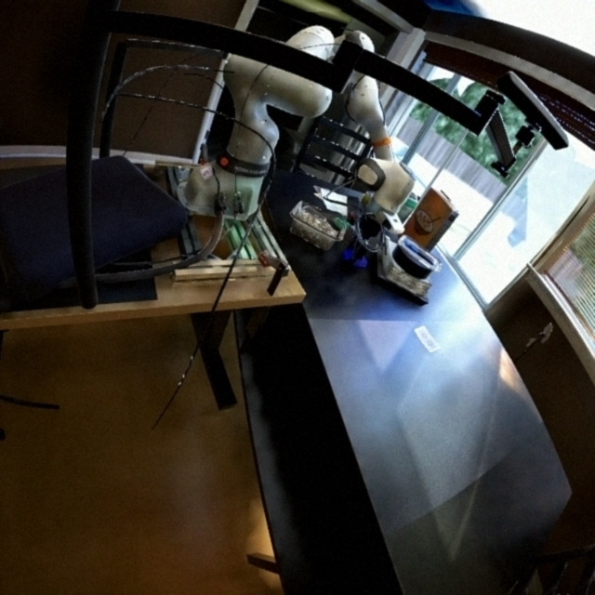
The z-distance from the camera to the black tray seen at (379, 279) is ninety-three centimetres.
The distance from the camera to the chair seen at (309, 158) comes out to one hundred seventy-three centimetres.
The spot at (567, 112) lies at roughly one hundred one centimetres from the camera.
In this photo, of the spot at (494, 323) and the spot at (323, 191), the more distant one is the spot at (494, 323).
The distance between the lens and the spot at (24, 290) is thirty-five centimetres.
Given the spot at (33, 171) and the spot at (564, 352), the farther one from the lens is the spot at (564, 352).
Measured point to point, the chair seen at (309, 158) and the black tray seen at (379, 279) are one hundred fifteen centimetres apart.
